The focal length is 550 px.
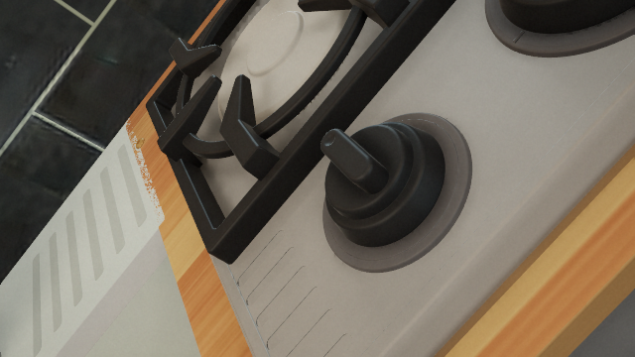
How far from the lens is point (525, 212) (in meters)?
0.126

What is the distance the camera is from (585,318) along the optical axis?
12.1 centimetres

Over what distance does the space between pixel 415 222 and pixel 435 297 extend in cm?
1.9

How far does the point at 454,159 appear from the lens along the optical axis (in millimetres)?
142

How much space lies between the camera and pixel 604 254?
12.1 cm

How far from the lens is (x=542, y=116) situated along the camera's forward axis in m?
0.133

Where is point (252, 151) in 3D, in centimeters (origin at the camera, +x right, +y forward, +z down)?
(-2.1, 17.7, -0.9)

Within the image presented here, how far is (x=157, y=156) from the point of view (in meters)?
0.299

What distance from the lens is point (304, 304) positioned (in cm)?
15.8

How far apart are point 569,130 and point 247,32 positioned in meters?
0.163

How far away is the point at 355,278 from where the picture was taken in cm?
14.9

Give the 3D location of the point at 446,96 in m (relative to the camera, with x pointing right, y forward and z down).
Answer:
(0.037, 0.157, -0.023)

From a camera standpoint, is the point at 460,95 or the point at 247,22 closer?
the point at 460,95

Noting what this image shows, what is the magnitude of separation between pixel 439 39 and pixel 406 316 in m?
0.087

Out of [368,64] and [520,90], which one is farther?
[368,64]

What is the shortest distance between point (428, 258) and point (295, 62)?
0.340 ft

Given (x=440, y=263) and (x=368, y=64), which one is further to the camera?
(x=368, y=64)
